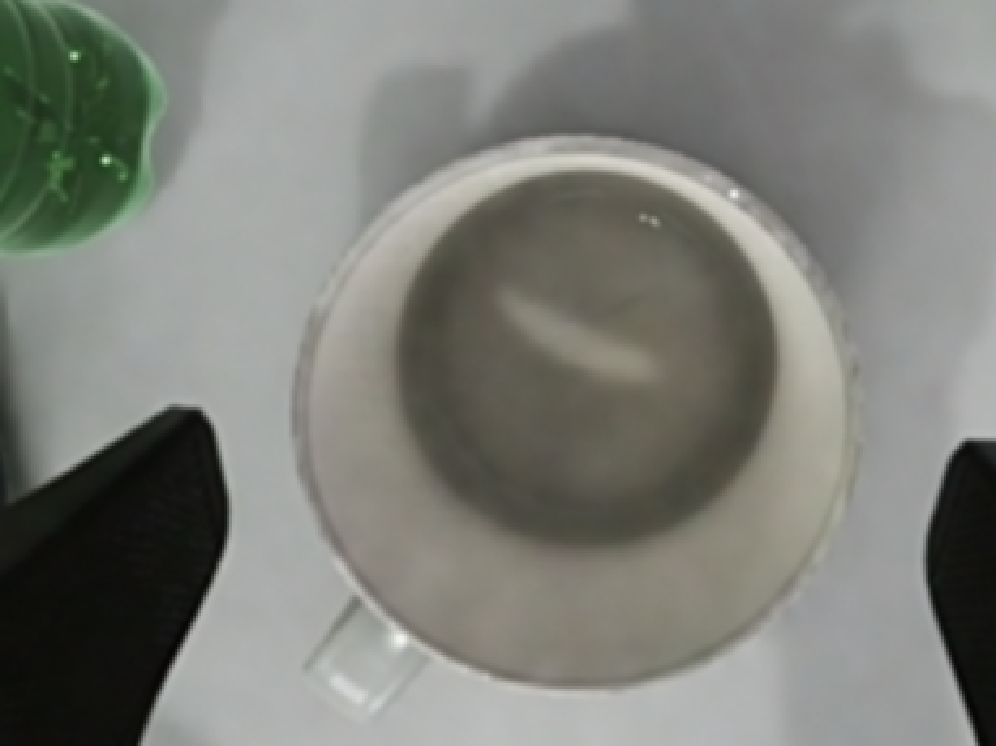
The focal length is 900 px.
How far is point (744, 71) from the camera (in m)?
0.207
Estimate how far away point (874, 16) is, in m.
0.204
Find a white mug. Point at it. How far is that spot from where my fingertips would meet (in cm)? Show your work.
Where the fingertips would meet: at (577, 486), depth ≈ 11.8 cm
White mug: at (577, 462), depth ≈ 21.0 cm
Forward = object depth - fingertip depth = 21.0 - 11.8 = 9.2 cm
Right of the fingertips ≈ 0.0 cm
Down from the fingertips ≈ 1.2 cm
Distance = √(forward² + right² + down²) = √(9.2² + 0.0² + 1.2²) = 9.3 cm
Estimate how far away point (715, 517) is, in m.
0.187
